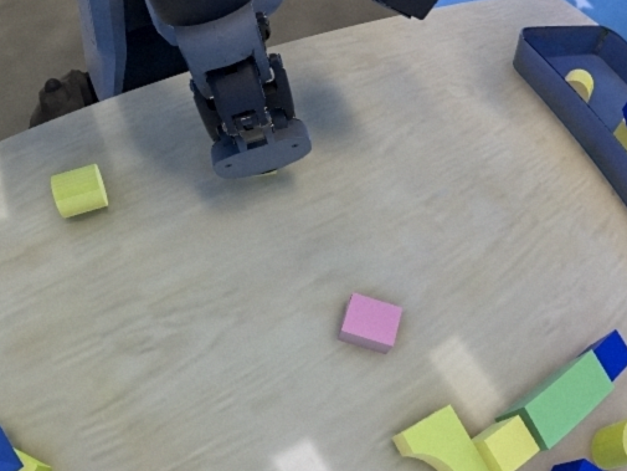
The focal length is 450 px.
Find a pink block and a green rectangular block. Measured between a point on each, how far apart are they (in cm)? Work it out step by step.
Pink block: at (365, 326), depth ≈ 23.4 cm
Green rectangular block: at (584, 382), depth ≈ 19.4 cm
Gap across the image ≈ 12.4 cm
Depth gap = 23.4 - 19.4 = 4.0 cm
Total distance = √(gap across the image² + depth gap²) = √(12.4² + 4.0²) = 13.0 cm
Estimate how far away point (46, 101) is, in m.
0.87
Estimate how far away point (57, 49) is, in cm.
160.4
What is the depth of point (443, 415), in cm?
20.0
